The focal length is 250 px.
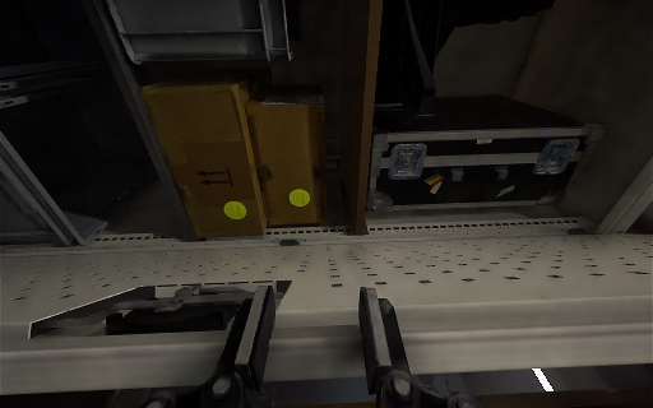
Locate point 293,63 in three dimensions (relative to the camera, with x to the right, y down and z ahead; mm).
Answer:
(-134, -580, 1032)

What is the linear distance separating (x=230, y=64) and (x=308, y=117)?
2.127 feet

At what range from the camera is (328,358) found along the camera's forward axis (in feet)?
0.370

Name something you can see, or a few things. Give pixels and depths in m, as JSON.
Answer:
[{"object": "carton", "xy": [290, 174], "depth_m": 0.698}]

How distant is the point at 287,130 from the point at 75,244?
73.8 centimetres

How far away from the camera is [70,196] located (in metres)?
0.939

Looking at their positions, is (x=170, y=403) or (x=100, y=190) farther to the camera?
(x=100, y=190)

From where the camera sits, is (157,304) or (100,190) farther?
(100,190)

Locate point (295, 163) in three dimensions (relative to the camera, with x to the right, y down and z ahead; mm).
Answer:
(-85, -109, 682)

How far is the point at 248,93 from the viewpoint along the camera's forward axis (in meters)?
0.636

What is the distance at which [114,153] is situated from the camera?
1.176 metres

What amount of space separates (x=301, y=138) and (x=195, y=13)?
31.3 cm

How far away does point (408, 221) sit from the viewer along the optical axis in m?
0.874

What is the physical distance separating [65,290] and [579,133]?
43.26 inches

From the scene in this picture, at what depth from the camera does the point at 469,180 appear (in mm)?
774

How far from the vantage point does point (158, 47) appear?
1.623ft

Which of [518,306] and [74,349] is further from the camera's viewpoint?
[518,306]

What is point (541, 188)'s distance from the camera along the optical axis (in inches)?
31.52
